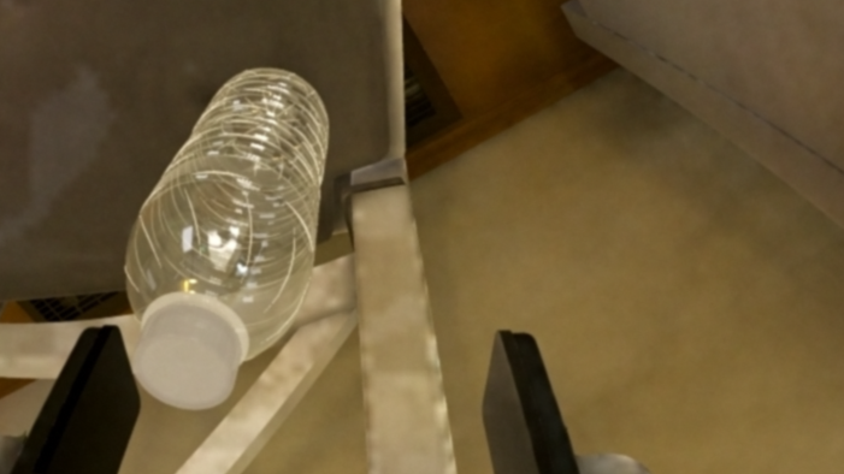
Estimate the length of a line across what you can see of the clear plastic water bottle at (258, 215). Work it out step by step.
Actual size ≈ 5.6 cm
Opposite edges: (157, 182), (316, 235)
Apparent size = √((316 − 157)² + (235 − 182)²) = 168 px
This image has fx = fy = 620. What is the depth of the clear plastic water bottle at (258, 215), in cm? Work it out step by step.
Depth = focal length × actual size ÷ apparent size = 620 × 5.6 ÷ 168 = 20.7 cm
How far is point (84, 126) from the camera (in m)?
0.325
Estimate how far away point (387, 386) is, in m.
0.247
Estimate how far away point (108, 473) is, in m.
0.092
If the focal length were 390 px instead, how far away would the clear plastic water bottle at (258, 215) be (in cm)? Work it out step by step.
Depth = focal length × actual size ÷ apparent size = 390 × 5.6 ÷ 168 = 13.0 cm
